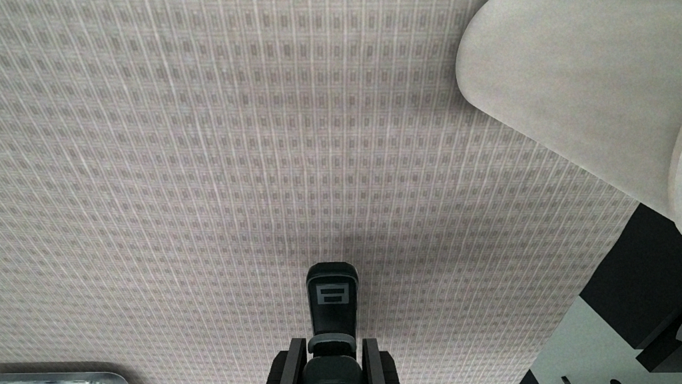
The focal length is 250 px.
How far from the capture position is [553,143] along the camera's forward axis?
0.227 ft

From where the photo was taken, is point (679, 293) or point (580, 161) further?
point (679, 293)

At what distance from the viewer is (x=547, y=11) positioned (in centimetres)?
6.2

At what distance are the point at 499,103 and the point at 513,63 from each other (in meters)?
0.017

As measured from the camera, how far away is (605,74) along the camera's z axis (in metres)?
0.046

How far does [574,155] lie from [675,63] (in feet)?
0.101

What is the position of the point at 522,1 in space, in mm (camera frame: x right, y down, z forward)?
(56, -58, 75)

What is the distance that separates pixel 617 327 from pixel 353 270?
1.066ft

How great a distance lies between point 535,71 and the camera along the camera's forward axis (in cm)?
6.4

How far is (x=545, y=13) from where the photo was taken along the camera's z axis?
2.47 inches

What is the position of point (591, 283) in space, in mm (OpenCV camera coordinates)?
(291, 106, 285)

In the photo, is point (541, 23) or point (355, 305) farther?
point (355, 305)

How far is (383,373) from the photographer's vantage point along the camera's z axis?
10.7 centimetres

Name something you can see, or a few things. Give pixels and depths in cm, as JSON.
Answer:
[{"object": "black stapler", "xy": [329, 282], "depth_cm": 13.7}]

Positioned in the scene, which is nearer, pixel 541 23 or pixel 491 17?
pixel 541 23

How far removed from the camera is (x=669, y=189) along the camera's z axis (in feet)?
0.125

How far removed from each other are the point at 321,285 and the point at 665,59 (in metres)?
0.136

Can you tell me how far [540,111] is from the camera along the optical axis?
0.066 m
